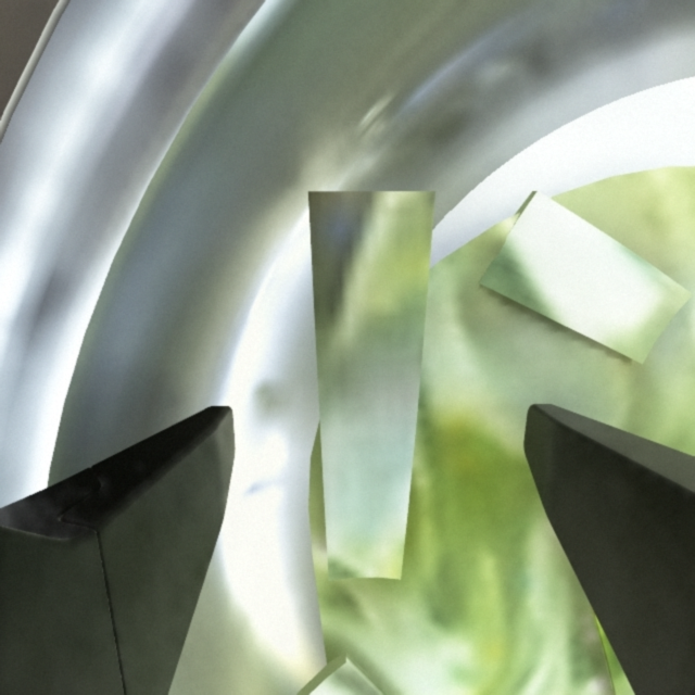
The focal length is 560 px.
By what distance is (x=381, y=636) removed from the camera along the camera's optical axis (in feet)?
0.47

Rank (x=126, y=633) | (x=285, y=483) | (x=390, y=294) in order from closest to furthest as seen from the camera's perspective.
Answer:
1. (x=126, y=633)
2. (x=390, y=294)
3. (x=285, y=483)

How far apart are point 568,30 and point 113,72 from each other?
11.2 centimetres

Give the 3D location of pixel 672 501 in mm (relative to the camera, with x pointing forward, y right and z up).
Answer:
(68, 40, -19)

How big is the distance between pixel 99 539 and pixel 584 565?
0.235 feet

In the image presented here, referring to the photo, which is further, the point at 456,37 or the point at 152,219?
the point at 456,37

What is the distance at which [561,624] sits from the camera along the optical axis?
0.14m

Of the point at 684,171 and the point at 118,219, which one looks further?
the point at 684,171

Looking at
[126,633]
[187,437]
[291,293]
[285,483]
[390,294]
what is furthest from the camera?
[285,483]

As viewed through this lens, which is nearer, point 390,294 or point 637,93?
point 390,294

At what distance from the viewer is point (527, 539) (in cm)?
13.6

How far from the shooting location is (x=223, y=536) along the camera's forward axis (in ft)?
0.47

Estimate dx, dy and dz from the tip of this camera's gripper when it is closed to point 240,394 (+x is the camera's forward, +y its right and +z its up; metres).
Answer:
(0.028, -0.033, 0.005)

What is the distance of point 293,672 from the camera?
16.8 centimetres

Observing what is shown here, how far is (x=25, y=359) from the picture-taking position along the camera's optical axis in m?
0.07

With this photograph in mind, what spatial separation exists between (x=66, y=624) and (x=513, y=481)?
10.1 centimetres

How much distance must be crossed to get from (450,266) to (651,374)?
5.0cm

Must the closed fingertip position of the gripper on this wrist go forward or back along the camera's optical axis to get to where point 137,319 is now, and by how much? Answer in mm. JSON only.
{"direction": "back", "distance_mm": 30}

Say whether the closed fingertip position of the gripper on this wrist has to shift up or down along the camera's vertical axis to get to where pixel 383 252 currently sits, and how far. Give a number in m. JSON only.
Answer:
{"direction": "up", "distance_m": 0.035}

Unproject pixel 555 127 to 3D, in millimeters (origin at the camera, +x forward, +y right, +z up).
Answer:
(142, 53, 56)

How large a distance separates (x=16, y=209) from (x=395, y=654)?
0.443ft

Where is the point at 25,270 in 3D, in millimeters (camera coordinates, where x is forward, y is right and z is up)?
(64, -37, 9)

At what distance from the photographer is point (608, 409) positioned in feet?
0.40

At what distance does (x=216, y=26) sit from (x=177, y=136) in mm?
13

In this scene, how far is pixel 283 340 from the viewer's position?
0.477 ft

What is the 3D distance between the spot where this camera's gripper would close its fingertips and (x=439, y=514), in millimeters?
40

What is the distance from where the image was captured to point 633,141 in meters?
0.14
